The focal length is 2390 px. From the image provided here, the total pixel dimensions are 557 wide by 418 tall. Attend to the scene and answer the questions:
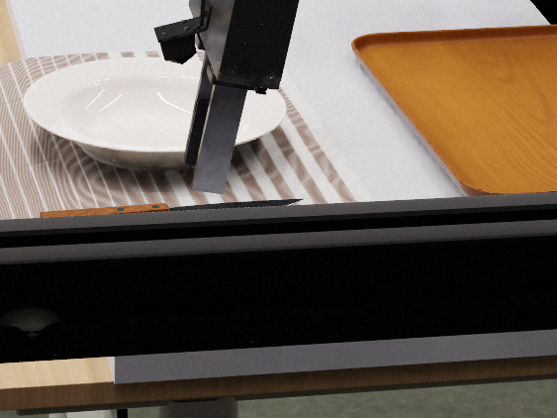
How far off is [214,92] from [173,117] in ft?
0.984

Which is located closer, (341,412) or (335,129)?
(335,129)

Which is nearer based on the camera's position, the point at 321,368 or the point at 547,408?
the point at 321,368

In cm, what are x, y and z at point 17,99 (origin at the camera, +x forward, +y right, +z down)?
(203.3, -22.2, -9.3)

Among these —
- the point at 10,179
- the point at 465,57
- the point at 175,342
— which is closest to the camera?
the point at 175,342

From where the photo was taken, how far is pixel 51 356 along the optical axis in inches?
33.49

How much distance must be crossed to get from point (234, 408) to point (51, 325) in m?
0.841

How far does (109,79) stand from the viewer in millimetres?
1993

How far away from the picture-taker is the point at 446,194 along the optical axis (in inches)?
73.70

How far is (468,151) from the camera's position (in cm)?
194.8

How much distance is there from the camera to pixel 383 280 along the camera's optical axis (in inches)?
34.61

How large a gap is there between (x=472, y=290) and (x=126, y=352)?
5.18 inches

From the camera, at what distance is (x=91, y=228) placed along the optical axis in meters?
0.863

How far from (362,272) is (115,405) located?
81.9cm

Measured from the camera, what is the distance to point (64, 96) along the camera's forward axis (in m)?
1.953

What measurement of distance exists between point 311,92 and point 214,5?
405mm

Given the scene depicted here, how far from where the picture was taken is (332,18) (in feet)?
7.375

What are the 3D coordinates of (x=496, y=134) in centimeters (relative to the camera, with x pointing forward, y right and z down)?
(198.4, 18.1, -6.2)

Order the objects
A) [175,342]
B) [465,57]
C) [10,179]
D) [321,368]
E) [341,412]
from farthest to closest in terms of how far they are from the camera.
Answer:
[341,412] → [465,57] → [10,179] → [321,368] → [175,342]

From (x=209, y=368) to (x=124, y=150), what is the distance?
275 millimetres

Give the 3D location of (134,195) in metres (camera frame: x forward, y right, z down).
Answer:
(1.846, -0.111, -0.010)

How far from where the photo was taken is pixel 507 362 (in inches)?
65.61

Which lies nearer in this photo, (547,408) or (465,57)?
(465,57)
